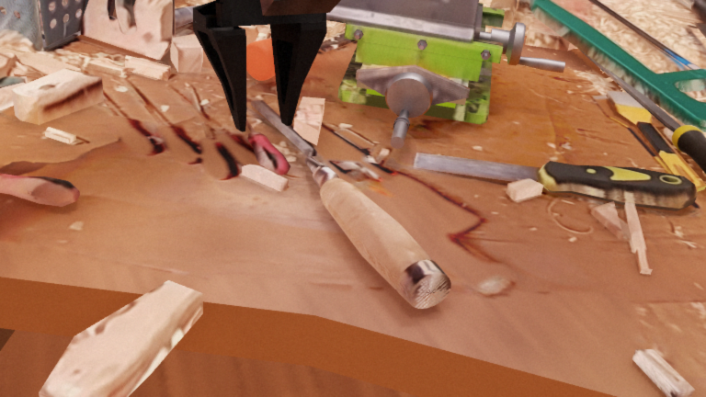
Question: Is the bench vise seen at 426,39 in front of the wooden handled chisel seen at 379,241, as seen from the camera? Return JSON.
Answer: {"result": false}

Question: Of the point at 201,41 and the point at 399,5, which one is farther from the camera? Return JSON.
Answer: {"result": "point at 399,5"}

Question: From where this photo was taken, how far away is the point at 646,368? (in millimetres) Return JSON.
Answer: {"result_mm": 449}

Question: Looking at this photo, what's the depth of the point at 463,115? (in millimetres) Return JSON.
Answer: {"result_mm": 677}

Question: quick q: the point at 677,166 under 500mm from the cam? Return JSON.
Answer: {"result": false}

